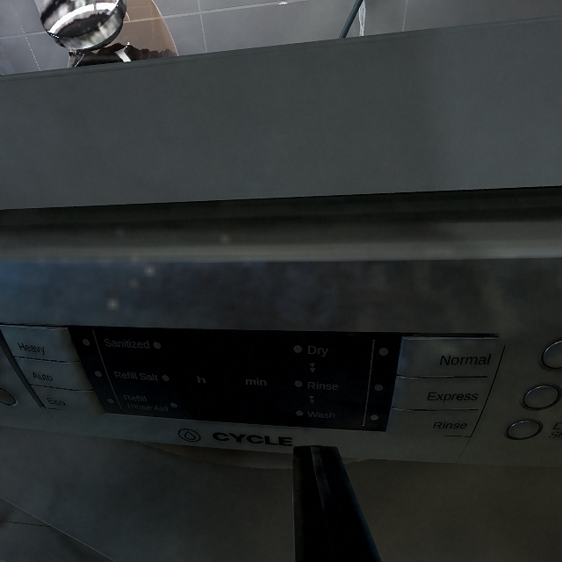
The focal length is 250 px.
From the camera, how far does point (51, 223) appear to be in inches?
4.56

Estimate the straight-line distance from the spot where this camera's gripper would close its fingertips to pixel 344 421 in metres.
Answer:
0.040

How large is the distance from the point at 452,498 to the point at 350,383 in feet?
0.449

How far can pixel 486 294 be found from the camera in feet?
0.239

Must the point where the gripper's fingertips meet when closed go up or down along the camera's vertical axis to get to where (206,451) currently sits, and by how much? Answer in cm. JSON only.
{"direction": "down", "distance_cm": 4.8}

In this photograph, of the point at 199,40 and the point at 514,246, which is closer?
the point at 514,246

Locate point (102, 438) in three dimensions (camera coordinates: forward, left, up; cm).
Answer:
(13.8, 10.1, -8.9)

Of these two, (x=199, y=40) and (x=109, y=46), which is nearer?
(x=109, y=46)

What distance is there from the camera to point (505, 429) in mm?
91

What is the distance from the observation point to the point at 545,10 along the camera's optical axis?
0.456 m

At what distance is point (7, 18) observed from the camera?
1.736ft

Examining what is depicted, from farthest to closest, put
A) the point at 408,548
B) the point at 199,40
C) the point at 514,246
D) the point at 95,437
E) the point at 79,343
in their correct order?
1. the point at 199,40
2. the point at 408,548
3. the point at 95,437
4. the point at 79,343
5. the point at 514,246

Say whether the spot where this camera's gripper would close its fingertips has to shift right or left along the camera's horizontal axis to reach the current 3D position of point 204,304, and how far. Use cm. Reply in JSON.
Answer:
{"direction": "left", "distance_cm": 3.4}

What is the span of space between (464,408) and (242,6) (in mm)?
728

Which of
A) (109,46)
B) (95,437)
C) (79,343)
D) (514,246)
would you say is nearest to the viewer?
(514,246)

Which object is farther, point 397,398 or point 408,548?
point 408,548

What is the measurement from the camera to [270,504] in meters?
0.172

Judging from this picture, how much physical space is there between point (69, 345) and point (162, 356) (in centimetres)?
3.7

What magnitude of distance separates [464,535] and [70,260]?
0.300 m

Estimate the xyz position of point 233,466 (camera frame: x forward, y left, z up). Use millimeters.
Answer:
(144, 28, -109)

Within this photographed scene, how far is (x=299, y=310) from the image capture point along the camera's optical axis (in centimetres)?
8.0

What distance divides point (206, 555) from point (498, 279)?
1.347 feet

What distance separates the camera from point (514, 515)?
15.8 centimetres

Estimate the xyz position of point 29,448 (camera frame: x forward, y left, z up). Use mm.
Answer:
(158, 162, -108)

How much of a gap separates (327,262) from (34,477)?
0.286 m

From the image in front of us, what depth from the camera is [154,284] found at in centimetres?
8.3

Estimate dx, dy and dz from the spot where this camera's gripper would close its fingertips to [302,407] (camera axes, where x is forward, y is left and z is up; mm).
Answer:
(35, 0, 2)
